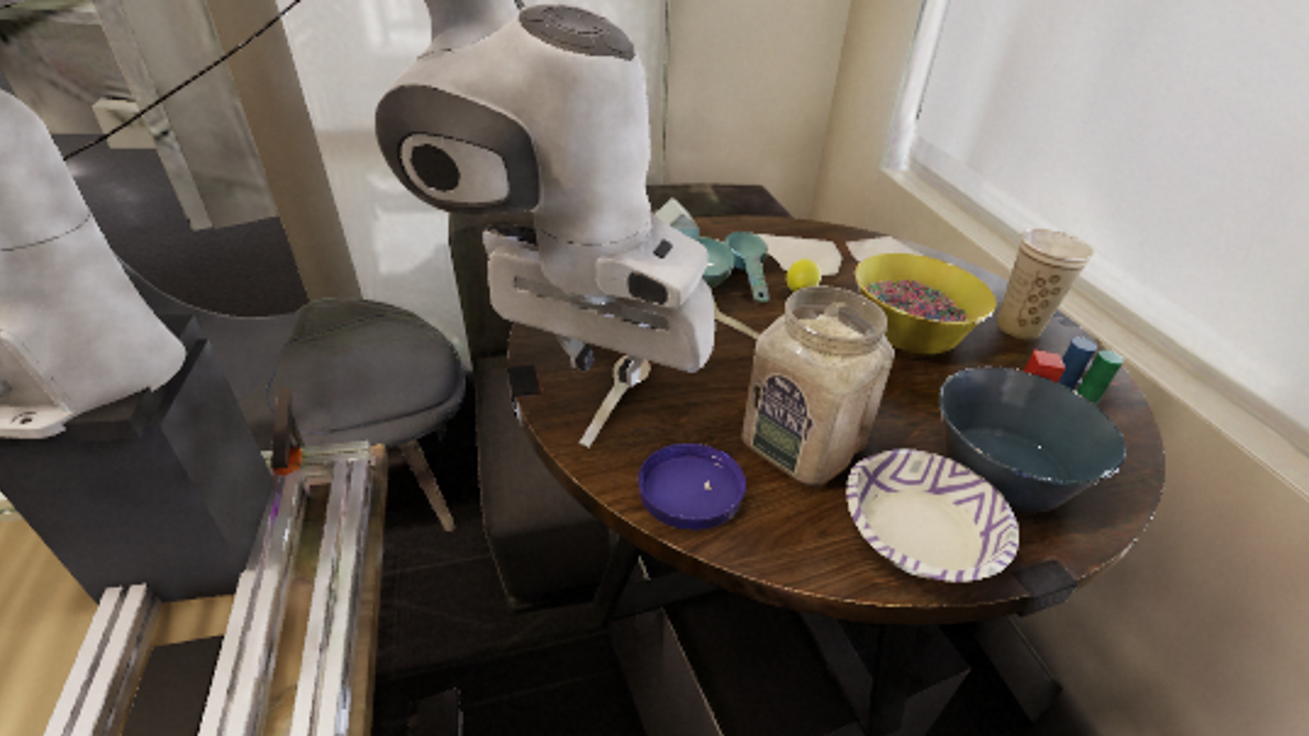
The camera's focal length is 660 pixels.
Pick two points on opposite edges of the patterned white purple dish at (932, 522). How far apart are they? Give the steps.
Physical span: about 14.7 cm
Edges: (848, 475), (1013, 557)
Apparent span = sqrt((1013 - 848)^2 + (557 - 475)^2) = 184 px
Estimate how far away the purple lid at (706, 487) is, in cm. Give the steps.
Physical span: about 9.6 cm
Edges: (638, 487), (745, 487)
Apparent span = 745 - 638 = 107 px
Distance from the camera = focal length * physical span / apparent span = 660 * 9.6 / 107 = 59.2 cm
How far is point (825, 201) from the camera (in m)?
2.264
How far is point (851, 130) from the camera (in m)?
2.045
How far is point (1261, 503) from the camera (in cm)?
105.4
